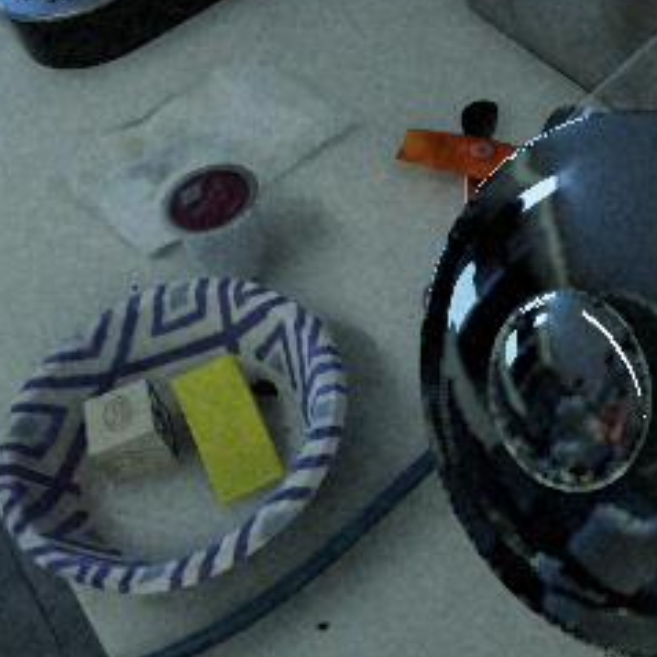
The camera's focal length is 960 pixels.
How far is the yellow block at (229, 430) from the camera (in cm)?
43.1
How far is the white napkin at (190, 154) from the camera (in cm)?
55.8
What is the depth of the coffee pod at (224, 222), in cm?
46.4
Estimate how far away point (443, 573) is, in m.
0.373
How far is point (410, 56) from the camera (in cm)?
57.1
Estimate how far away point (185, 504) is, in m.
0.415
